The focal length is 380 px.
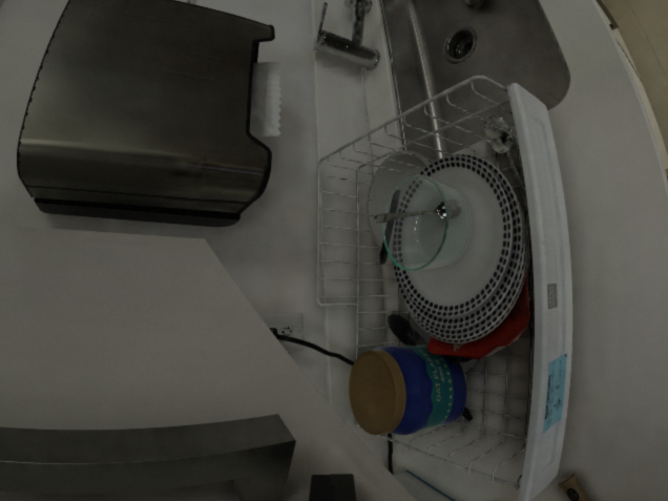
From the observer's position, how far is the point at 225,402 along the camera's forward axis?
143mm

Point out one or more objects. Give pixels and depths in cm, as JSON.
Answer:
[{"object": "blue jar", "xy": [432, 397], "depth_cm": 57.5}, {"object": "dinner plate", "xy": [523, 248], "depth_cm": 46.2}, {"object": "dish rack", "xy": [544, 434], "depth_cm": 38.6}]

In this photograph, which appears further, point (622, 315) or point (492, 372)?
point (492, 372)

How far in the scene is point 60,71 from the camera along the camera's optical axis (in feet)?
1.22

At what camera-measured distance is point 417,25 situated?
95.5 cm

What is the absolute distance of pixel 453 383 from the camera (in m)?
0.60

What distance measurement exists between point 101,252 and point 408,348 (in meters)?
0.53

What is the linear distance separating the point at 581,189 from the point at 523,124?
15.3 centimetres

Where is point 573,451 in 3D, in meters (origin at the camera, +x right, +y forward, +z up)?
(0.365, 0.436, -0.310)

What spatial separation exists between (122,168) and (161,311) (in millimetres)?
321

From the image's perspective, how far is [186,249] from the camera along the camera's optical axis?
1.041 ft

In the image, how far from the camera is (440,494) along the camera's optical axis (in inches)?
24.99

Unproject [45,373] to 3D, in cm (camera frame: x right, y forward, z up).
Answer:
(-12.1, 11.9, -5.3)

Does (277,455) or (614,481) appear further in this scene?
(614,481)

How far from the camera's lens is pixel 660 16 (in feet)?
2.67

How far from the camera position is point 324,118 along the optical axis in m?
0.85

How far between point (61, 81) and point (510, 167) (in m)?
0.70

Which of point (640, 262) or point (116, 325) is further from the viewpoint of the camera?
point (640, 262)
